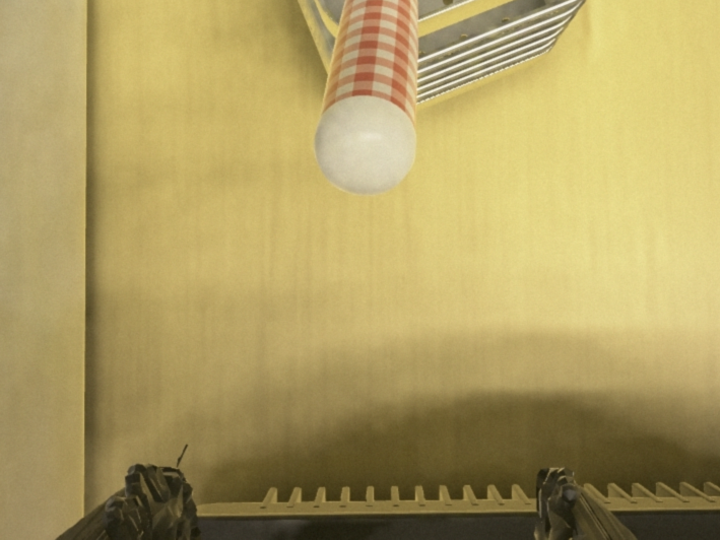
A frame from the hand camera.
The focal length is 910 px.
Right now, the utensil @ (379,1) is 0.09 meters from the gripper tips.
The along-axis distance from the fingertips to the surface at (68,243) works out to 0.15 meters.
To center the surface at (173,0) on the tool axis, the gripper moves 0.07 meters left and 0.01 meters up.
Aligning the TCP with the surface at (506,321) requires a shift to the right.
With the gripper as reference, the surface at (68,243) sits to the left.
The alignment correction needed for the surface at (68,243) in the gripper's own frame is 0.09 meters left and 0.04 meters down.
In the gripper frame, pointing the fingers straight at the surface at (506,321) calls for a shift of 0.04 meters right and 0.08 meters down.
